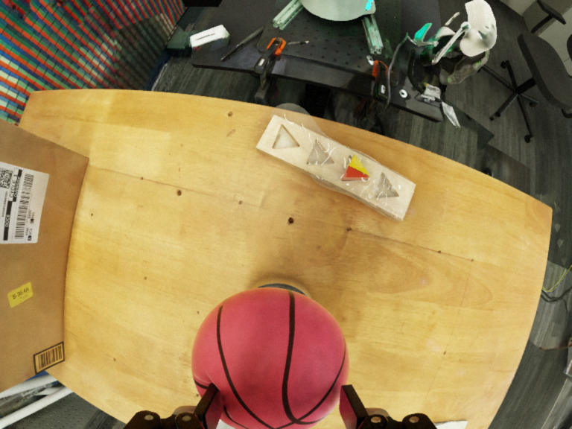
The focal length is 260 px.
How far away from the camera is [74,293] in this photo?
1.076 feet

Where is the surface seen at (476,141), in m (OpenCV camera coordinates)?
(1.104, -0.426, 1.192)

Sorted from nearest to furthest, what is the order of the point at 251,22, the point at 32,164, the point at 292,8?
the point at 32,164 → the point at 292,8 → the point at 251,22

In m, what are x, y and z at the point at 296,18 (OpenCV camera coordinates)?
(0.023, -0.439, 0.469)

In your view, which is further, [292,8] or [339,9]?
[292,8]

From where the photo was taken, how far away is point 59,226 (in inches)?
11.88

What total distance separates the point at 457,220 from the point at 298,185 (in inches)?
9.67

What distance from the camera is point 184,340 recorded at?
323 mm

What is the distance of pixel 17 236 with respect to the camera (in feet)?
0.702

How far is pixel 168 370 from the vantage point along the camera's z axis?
319 millimetres

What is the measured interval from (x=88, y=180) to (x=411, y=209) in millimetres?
503

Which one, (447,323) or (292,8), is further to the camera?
(292,8)

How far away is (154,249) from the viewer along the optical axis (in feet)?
1.092

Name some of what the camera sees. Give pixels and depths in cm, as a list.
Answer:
- white block (201, 45): 45.3 cm
- red ball (299, 352): 13.2 cm
- wooden board (345, 167): 31.2 cm

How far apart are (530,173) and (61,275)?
2.214m

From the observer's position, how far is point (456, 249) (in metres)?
0.330

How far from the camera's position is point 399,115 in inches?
47.33

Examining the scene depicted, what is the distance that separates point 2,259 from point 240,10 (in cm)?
67.7
